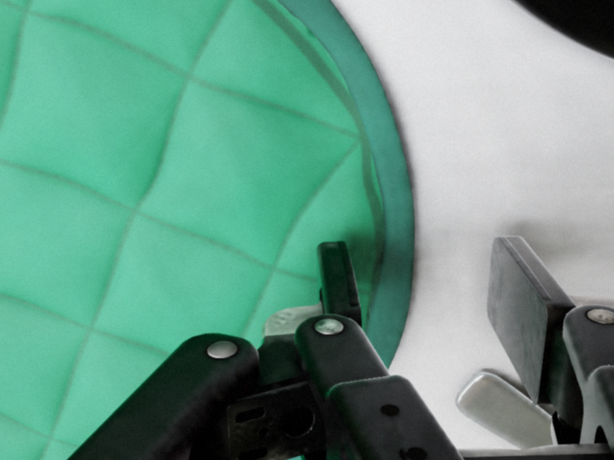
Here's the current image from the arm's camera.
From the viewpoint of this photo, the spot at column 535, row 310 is 0.139 m away.
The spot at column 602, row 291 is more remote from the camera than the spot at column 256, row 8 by 0.038 m.
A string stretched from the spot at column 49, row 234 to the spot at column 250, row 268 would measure 0.049 m.
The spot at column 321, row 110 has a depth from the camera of 0.166 m.
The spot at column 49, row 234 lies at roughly 0.170 m from the camera.
